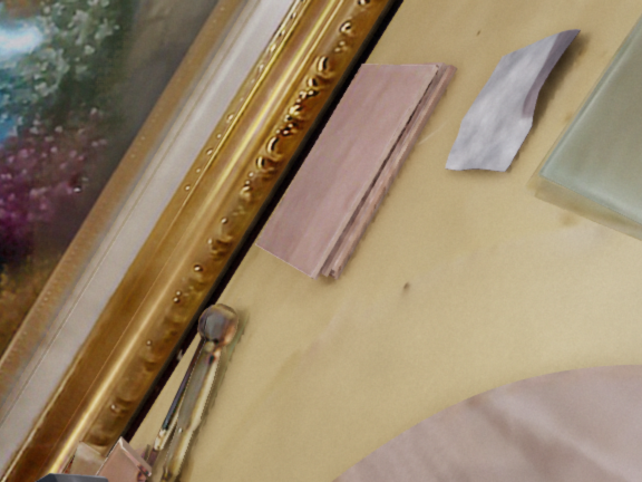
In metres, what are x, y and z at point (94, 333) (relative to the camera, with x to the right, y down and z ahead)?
(-0.203, 0.082, 0.861)

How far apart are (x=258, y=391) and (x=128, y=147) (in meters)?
0.27

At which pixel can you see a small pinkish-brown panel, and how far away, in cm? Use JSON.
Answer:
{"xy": [305, 210], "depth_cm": 74.9}

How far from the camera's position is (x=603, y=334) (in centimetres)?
44.6

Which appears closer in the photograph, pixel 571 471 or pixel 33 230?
pixel 571 471

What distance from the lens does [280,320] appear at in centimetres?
73.3

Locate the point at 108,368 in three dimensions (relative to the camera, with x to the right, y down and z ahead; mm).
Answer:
(-190, 114, 862)

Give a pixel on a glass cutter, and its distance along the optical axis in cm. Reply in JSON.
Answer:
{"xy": [214, 345], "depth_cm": 76.6}

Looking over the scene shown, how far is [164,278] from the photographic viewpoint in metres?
0.86

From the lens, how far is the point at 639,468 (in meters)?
0.39

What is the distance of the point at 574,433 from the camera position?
1.388ft

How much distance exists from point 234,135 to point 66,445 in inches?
12.38

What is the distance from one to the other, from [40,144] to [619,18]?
19.33 inches

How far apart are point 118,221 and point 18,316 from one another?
12.0 cm

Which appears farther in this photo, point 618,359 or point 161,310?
point 161,310

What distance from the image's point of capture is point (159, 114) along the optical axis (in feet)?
2.79

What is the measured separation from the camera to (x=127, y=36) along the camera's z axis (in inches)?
32.57

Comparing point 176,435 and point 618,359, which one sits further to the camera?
point 176,435

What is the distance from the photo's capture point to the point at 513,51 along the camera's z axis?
64.0 centimetres
